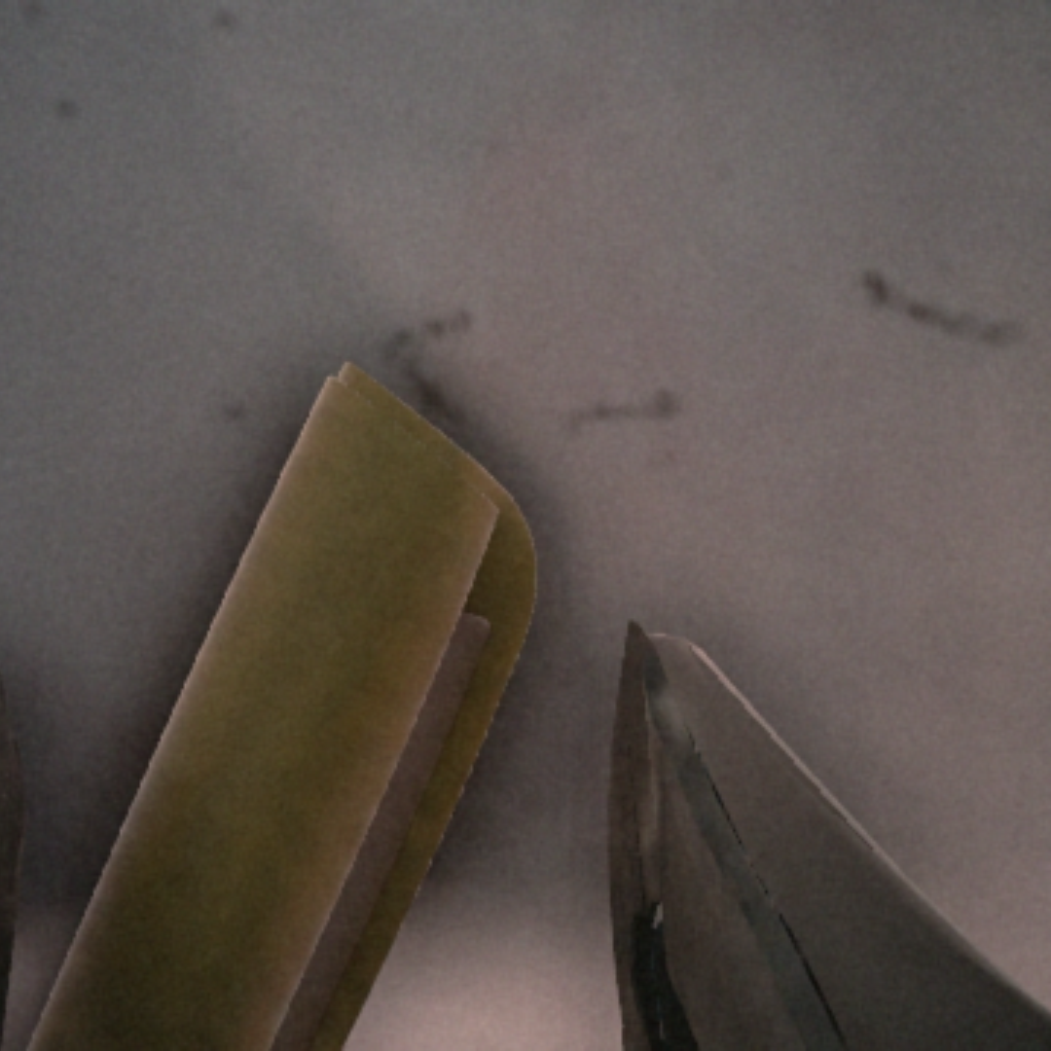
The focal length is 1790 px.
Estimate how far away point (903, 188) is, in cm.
10.8
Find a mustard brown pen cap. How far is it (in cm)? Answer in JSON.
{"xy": [284, 807], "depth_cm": 9.9}
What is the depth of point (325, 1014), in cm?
10.7
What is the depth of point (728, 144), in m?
0.11
